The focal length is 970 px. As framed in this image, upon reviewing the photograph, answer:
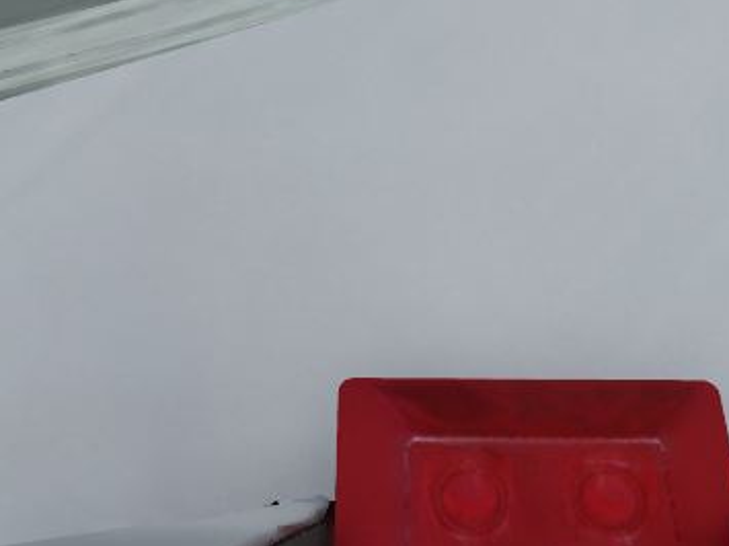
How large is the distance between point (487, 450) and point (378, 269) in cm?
6.2

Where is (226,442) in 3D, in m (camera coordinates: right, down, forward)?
(-0.017, 0.021, 0.122)

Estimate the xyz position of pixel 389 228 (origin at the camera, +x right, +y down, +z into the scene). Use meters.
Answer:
(0.004, -0.006, 0.140)

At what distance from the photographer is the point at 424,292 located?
0.134 meters

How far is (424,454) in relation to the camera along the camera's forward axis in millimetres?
77

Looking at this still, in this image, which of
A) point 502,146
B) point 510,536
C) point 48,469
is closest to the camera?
point 510,536

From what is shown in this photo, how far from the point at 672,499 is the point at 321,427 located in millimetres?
57

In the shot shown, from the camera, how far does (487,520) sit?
0.242 ft

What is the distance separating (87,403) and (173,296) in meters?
0.019

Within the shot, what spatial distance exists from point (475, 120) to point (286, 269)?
0.131ft

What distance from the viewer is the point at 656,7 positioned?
16.6cm

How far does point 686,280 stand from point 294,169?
0.059 m

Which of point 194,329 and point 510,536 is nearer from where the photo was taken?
point 510,536

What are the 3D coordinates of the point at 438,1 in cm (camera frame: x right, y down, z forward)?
(1.3, -4.7, 16.7)

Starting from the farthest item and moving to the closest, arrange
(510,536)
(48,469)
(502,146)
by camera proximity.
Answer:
1. (502,146)
2. (48,469)
3. (510,536)

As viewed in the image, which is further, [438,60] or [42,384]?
[438,60]

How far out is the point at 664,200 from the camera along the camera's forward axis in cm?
14.3

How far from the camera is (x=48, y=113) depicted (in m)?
0.152

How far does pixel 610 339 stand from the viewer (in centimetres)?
13.0

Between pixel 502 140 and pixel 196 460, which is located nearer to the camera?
pixel 196 460

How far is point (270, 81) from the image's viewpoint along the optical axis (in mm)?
156

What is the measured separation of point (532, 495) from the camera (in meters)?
0.075
